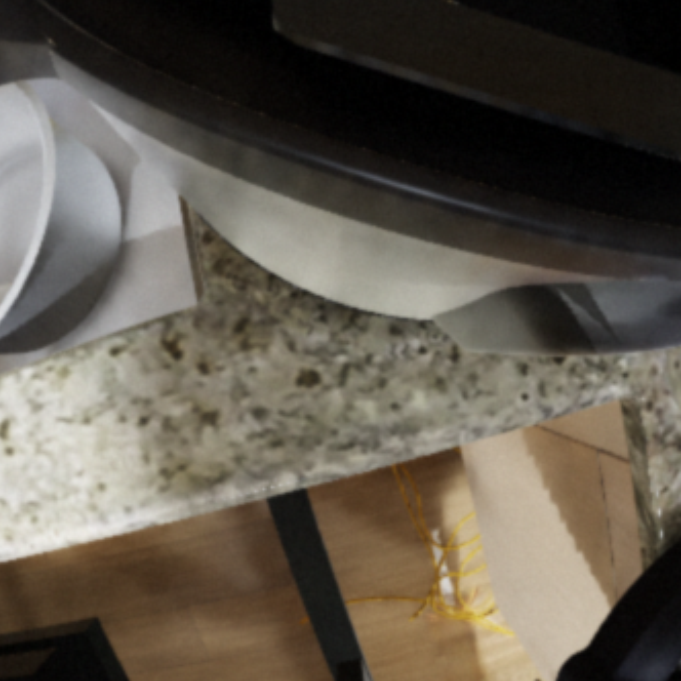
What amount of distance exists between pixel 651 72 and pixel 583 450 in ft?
1.414

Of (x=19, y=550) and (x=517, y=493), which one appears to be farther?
(x=517, y=493)

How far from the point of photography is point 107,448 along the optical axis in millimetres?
243

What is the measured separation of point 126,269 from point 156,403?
0.635ft

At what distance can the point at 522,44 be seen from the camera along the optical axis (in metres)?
0.048

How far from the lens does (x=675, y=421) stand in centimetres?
24.7

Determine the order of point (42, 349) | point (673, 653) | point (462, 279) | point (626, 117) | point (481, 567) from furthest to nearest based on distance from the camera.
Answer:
point (481, 567) > point (42, 349) > point (673, 653) > point (462, 279) > point (626, 117)

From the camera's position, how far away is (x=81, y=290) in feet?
1.152

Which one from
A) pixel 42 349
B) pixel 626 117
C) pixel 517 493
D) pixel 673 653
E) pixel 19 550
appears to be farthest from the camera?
pixel 517 493

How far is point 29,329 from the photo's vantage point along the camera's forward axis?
12.68 inches

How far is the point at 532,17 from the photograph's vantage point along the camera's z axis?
171 mm

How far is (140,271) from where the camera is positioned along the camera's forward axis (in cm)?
39.8

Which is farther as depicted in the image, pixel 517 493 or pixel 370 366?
pixel 517 493

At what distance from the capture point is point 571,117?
4.8 centimetres

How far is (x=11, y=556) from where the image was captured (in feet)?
0.796

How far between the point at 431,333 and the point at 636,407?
0.391 feet

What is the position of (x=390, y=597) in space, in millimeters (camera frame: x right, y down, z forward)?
(103, 559, 1074)

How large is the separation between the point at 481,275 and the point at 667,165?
36mm

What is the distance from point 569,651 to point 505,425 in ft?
1.640

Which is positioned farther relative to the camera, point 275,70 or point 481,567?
point 481,567

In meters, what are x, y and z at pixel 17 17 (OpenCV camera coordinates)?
(-0.043, -0.044, 0.054)

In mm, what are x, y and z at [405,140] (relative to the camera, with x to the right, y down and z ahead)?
(7, -24, 60)

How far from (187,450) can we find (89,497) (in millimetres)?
60
